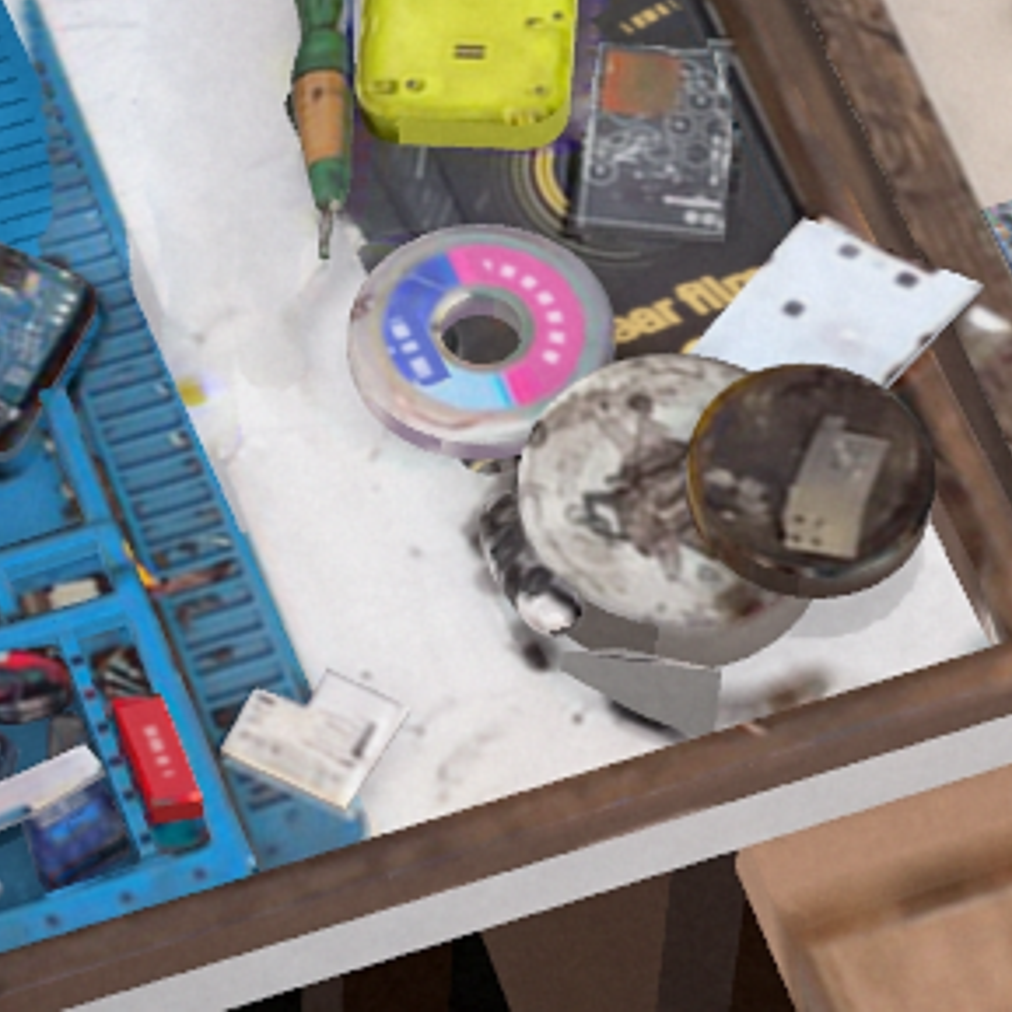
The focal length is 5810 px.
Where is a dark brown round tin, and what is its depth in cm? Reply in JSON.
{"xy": [786, 488], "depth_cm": 121.2}
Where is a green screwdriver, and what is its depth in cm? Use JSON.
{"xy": [323, 162], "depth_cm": 127.8}
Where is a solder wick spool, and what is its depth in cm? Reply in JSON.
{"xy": [414, 369], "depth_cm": 125.1}
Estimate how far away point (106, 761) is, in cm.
119.5
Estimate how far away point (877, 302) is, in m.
1.259
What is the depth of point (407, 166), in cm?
129.0
